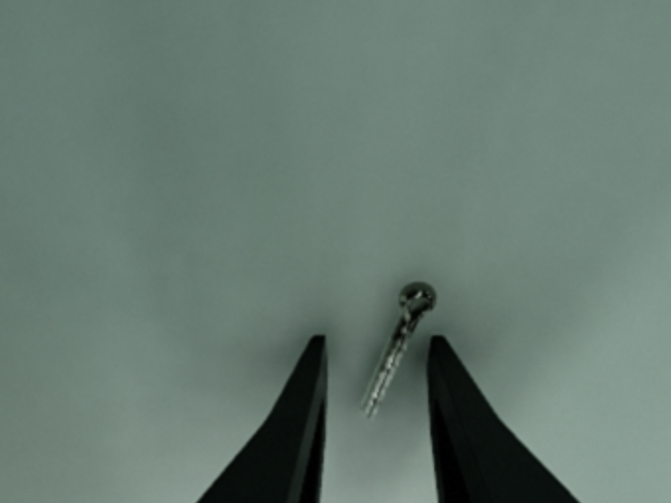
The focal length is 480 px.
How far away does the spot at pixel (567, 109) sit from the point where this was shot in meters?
0.080
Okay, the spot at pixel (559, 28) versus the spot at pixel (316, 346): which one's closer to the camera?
spot at pixel (559, 28)
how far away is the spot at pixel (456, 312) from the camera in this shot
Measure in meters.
0.113
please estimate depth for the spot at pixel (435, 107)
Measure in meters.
0.081
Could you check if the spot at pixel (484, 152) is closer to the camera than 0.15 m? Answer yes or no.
yes
